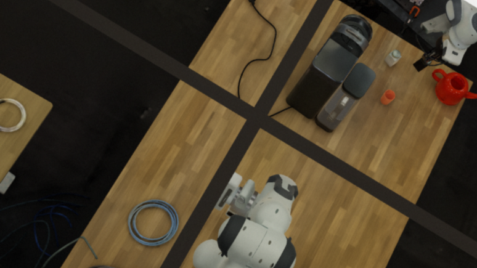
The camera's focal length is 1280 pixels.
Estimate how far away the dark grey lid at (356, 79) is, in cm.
404.5
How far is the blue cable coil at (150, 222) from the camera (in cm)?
412.2
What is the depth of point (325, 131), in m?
4.407
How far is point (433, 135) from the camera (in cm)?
453.4
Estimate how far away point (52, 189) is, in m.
4.785
